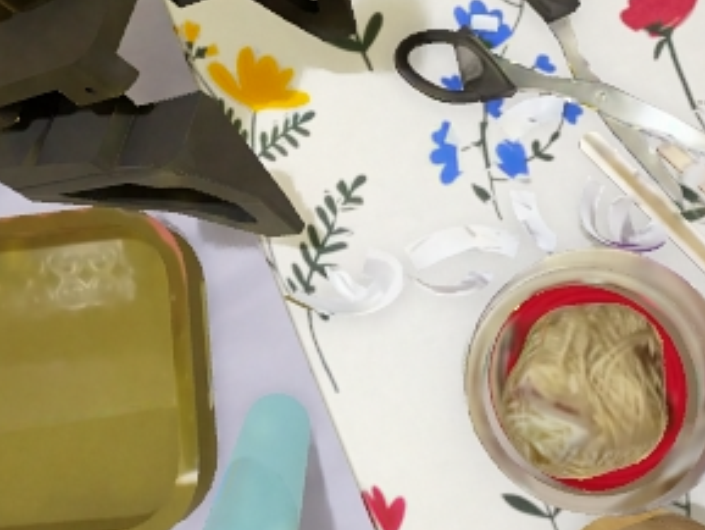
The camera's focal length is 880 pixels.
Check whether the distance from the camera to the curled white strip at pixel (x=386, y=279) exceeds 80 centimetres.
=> no
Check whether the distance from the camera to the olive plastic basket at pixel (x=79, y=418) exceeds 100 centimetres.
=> no
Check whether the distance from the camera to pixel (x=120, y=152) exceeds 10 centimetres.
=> yes
